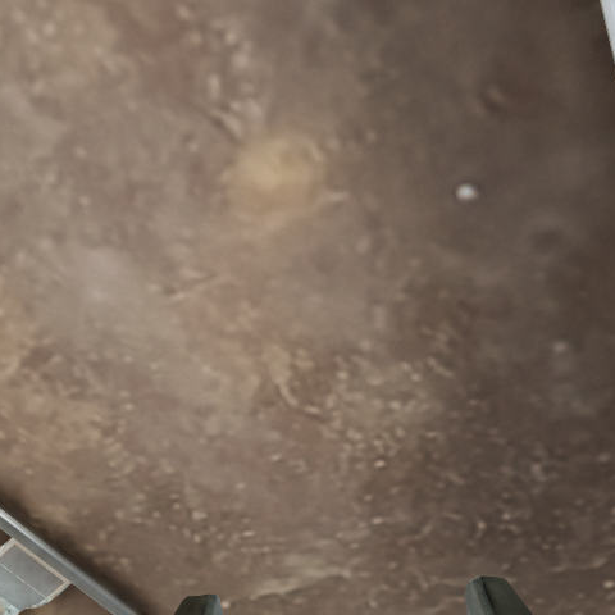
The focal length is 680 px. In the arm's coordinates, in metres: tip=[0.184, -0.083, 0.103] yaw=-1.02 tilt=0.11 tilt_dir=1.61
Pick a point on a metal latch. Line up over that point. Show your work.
Metal latch: pixel (14, 590)
Where the gripper would land: (361, 291)
Offset right in the image ≈ -0.132 m
Offset up in the image ≈ -0.123 m
Image right, in the arm's axes = (cos(yaw), sin(yaw)) = (cos(-1.02), sin(-1.02)) = (0.523, -0.852)
Image up, in the arm's axes = (-sin(yaw), cos(yaw)) = (0.852, 0.523)
Move = offset right * image right + offset up * image up = -0.132 * (0.523, -0.852) + (-0.123) * (0.852, 0.523) = (-0.174, 0.048) m
New position = tip + move = (0.184, -0.083) + (-0.174, 0.048) = (0.010, -0.035) m
Length of the move = sqrt((-0.174)^2 + 0.048^2) = 0.180 m
Lined up already (within 0.02 m)? 0.180 >= 0.02, so no
